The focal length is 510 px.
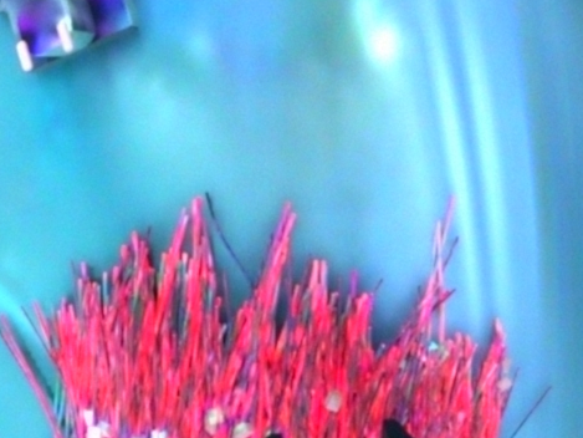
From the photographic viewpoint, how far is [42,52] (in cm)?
11.2

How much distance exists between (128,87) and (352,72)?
0.06 meters

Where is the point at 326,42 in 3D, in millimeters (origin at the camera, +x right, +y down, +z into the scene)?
(9, -47, 131)

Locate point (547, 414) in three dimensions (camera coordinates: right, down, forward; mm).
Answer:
(96, 72, 163)

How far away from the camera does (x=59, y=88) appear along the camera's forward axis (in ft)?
0.45

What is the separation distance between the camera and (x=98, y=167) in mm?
143

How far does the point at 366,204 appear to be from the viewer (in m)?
0.14

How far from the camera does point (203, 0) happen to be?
0.13 m

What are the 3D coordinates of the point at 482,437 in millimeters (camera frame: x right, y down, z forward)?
(65, 74, 153)

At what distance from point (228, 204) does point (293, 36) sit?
0.165 feet

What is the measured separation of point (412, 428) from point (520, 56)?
0.12m

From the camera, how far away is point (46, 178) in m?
0.14

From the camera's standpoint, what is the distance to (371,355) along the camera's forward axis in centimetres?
14.6

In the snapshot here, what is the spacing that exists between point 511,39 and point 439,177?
46 millimetres

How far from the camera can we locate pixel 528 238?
0.14m

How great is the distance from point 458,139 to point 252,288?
0.07m

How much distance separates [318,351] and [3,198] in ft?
0.37

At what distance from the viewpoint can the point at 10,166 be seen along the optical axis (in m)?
0.14
